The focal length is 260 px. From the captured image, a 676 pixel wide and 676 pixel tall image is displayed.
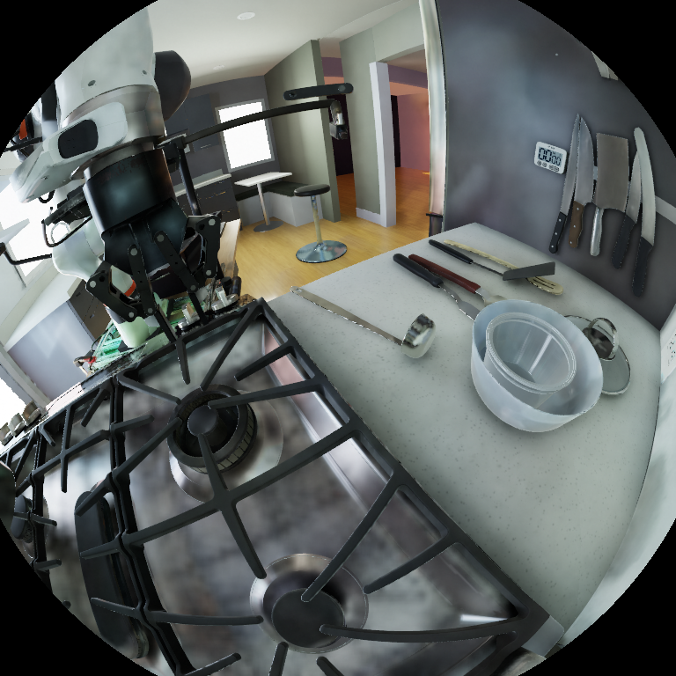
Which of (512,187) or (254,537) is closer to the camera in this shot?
(254,537)

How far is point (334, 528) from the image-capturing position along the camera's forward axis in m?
0.219

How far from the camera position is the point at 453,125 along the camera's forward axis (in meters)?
0.546

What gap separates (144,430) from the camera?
0.314m

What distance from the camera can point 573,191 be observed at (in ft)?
1.197

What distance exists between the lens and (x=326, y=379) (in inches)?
10.43

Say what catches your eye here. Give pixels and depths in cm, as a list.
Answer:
- knife (618, 260): 33.1 cm
- metal ladle (420, 341): 29.6 cm

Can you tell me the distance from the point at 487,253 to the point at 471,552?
593mm

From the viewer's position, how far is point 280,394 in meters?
0.261

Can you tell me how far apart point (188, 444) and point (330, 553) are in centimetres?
21.7

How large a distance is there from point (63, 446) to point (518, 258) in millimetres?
940

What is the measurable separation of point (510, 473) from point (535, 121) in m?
0.734

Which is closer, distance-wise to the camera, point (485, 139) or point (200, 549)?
point (200, 549)

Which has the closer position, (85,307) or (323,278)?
(323,278)

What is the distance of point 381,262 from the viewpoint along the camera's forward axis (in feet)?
1.716

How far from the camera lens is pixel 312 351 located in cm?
36.0

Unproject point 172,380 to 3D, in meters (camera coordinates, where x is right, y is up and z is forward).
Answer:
(-0.257, -0.066, 0.350)

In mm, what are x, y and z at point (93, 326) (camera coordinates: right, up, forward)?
(-1396, 63, 1051)
